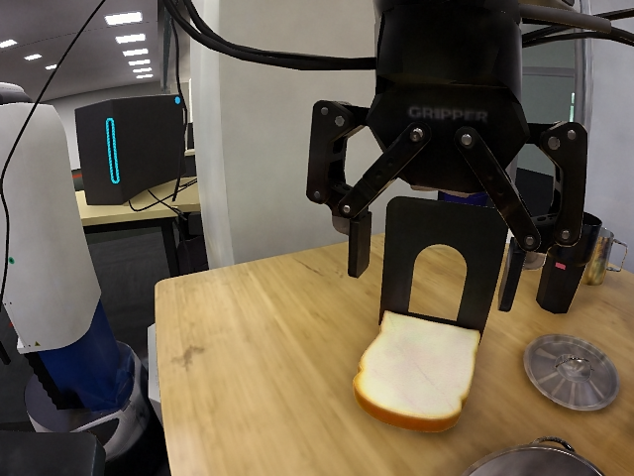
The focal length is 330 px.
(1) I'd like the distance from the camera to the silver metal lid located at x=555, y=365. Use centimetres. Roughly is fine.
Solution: Around 26 cm
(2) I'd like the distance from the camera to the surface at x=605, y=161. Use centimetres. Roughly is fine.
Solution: Around 57 cm
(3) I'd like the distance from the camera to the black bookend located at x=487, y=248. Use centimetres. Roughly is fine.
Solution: Around 28 cm
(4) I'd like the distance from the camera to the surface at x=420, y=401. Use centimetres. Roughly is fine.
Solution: Around 23 cm
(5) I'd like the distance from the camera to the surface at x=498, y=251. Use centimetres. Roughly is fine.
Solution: Around 27 cm
